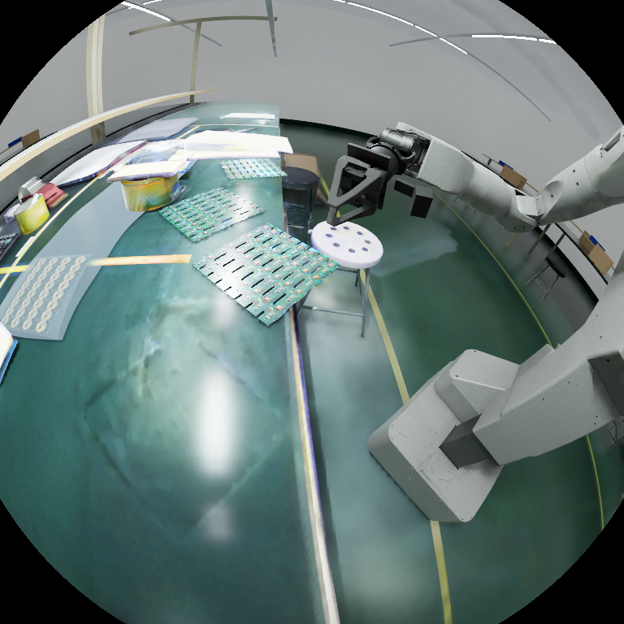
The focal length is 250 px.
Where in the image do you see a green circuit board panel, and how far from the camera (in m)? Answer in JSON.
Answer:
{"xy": [268, 300], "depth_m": 0.262}

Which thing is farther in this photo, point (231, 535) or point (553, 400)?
point (553, 400)

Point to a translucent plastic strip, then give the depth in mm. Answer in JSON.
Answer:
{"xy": [103, 224], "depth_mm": 304}

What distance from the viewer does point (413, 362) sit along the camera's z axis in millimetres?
1196

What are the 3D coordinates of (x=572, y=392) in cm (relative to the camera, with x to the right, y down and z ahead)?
(52.6, 16.3, 28.9)

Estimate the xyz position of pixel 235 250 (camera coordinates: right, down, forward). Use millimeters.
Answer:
(-99, -79, 306)

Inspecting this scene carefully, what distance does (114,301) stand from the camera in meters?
0.226

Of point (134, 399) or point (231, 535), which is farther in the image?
point (134, 399)

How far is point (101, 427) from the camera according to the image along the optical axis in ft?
0.476

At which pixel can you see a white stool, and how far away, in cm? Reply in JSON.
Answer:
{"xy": [365, 256], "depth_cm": 95.3}

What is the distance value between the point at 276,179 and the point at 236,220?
7.90 inches

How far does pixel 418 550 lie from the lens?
1.993ft

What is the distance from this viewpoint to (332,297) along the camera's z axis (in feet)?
4.524

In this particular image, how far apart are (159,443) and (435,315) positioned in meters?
1.579

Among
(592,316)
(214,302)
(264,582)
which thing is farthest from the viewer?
(592,316)

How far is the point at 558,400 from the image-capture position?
31.9 cm

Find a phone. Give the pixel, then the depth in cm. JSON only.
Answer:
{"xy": [175, 166], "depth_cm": 33.2}

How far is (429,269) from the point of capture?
177.0 cm

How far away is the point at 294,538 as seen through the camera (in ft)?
0.427

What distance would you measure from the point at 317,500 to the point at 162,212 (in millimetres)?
453

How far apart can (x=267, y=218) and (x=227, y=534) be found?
1.299 ft
